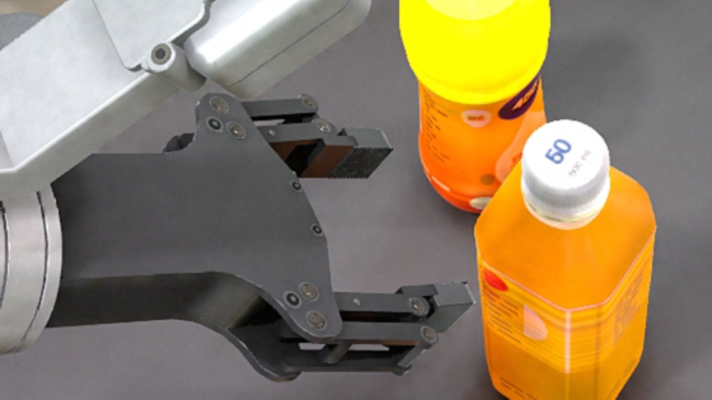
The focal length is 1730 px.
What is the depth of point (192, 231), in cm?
49.3
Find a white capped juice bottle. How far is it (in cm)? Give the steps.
Pixel: (590, 346)
Edge pixels: (479, 280), (650, 280)
Apparent span = 650 - 479 = 171 px
True span ≈ 7.3 cm
Depth = focal length * true span / apparent span = 1730 * 7.3 / 171 = 73.9 cm
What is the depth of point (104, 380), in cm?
82.7
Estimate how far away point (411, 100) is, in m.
0.89
